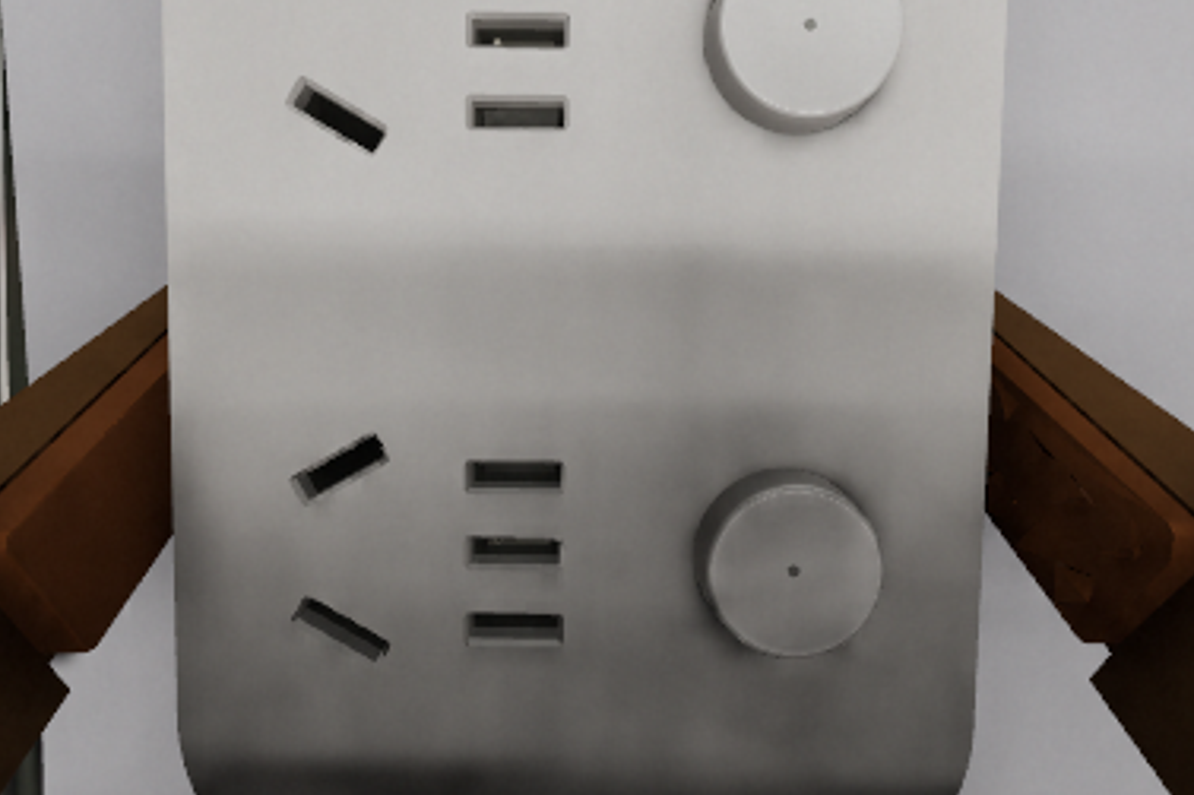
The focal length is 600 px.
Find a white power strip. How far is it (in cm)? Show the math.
Pixel: (473, 289)
Edges: (168, 239), (997, 239)
Size in the image = 997 - 168 = 829 px
Actual size ≈ 6.6 cm
Distance from the camera = focal length × actual size / size in the image = 600 × 6.6 / 829 = 4.8 cm
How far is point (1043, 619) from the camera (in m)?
0.089
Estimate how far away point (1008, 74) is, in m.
0.085
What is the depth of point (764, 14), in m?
0.045
